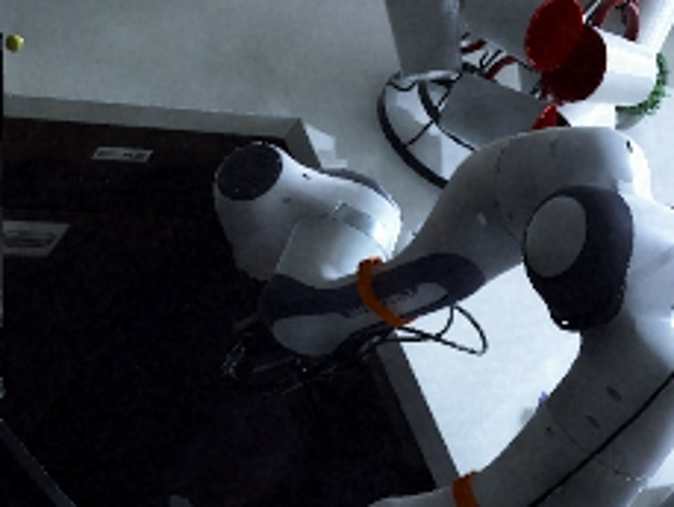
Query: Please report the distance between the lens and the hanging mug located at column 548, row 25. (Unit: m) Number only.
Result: 2.74
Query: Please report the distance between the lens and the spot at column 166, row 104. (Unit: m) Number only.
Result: 2.72
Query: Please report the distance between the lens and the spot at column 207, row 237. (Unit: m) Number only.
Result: 2.97
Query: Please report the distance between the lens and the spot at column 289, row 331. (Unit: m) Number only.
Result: 2.29
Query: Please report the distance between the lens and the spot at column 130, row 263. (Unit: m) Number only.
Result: 2.97
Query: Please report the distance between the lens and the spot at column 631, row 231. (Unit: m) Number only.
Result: 1.97
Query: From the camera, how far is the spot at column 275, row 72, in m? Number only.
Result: 2.87
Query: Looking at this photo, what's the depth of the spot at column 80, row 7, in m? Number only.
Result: 2.75
